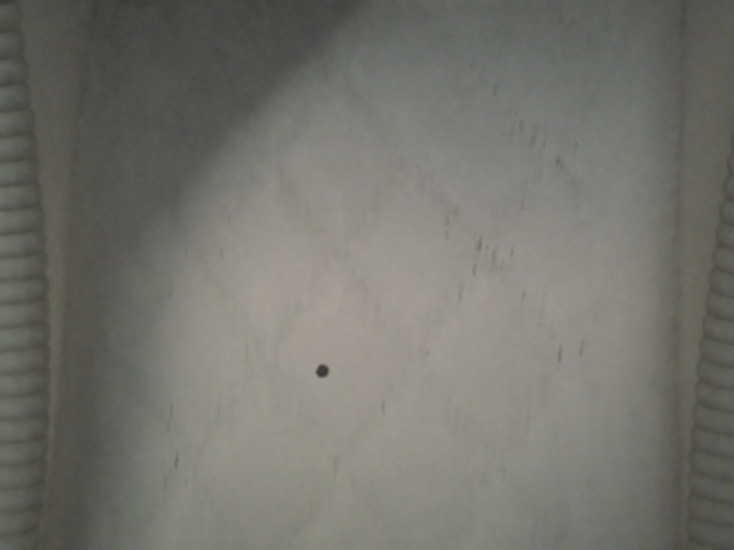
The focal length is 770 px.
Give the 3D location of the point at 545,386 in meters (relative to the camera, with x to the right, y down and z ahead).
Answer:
(0.021, 0.013, 0.094)

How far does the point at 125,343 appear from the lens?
3.59 inches

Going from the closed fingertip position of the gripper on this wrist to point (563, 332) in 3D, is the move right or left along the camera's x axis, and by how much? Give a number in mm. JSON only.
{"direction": "right", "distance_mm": 26}

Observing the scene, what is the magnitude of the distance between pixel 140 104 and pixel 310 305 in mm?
34

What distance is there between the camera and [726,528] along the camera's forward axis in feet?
0.235

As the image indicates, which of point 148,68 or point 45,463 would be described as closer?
point 45,463

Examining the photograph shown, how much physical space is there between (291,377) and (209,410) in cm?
1.1

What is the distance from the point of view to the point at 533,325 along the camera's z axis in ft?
0.313

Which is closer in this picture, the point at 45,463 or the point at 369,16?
the point at 45,463

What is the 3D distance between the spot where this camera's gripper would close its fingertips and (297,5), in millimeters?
72

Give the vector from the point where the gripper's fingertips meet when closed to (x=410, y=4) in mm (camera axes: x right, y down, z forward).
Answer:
(8, -72, 2)

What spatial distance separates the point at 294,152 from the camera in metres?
0.101

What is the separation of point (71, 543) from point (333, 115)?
6.1 cm

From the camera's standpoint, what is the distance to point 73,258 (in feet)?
0.287

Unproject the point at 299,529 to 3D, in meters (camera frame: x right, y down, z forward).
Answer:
(-0.008, 0.030, 0.090)

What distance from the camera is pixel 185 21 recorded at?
104 millimetres

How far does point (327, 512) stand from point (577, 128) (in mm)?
58

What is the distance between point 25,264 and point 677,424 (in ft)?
0.223

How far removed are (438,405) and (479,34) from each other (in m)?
0.051

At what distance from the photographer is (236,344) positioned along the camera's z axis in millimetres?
94

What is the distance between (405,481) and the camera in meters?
0.091

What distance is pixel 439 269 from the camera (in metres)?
0.097

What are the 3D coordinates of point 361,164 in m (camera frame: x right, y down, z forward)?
(-0.001, -0.014, 0.101)

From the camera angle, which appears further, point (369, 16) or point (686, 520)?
point (369, 16)
